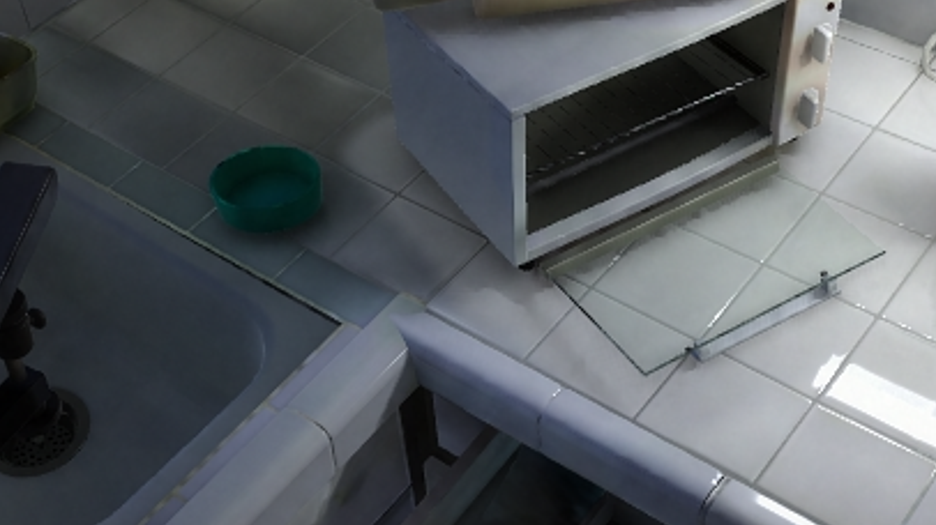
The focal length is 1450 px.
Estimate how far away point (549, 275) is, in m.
1.296
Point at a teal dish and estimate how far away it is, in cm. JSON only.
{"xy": [284, 171], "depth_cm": 143.7}
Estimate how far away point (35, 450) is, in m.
1.523
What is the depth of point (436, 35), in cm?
126.8
